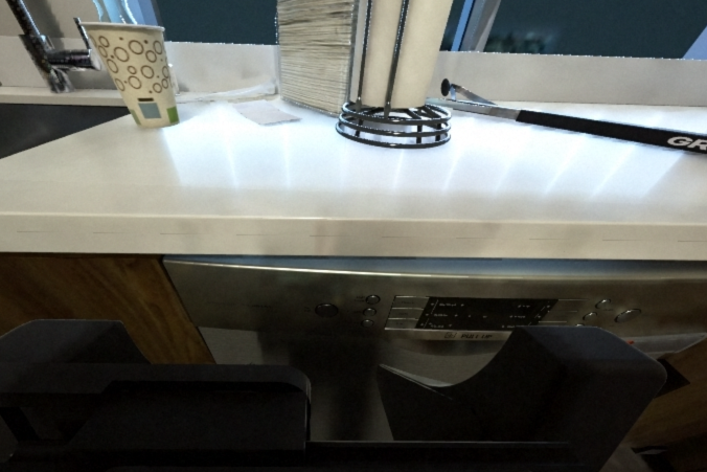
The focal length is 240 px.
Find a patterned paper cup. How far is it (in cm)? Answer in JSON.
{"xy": [143, 89], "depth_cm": 31.7}
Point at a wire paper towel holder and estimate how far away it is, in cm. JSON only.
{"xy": [380, 118], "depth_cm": 29.6}
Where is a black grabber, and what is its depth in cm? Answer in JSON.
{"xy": [670, 137], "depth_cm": 32.8}
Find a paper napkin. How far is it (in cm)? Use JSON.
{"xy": [259, 108], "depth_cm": 47.5}
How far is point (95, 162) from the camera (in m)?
0.25
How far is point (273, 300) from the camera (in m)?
0.22
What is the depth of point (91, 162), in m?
0.25
